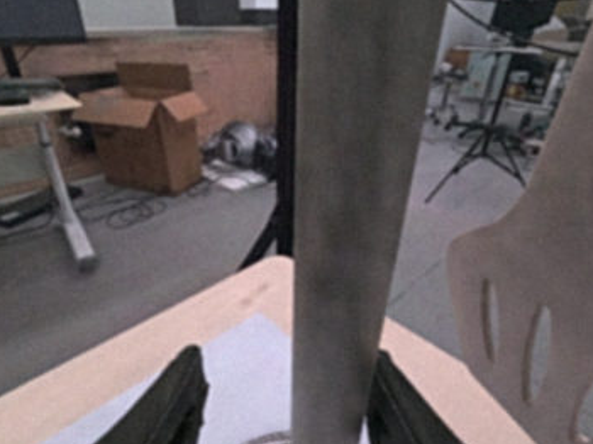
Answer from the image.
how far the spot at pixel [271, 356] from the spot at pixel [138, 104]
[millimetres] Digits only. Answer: 1786
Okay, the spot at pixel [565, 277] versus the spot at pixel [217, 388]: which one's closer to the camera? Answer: spot at pixel [565, 277]
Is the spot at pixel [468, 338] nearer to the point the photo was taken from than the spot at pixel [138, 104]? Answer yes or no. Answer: yes
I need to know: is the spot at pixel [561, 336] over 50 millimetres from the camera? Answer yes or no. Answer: yes
